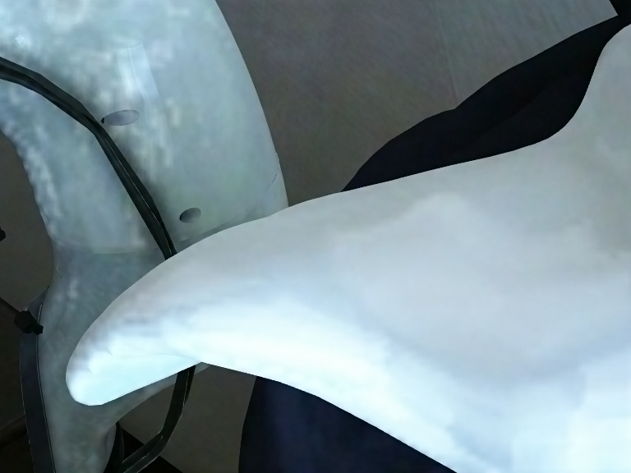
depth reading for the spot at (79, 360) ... 300 millimeters
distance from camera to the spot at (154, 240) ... 612 millimeters
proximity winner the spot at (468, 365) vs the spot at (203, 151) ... the spot at (468, 365)
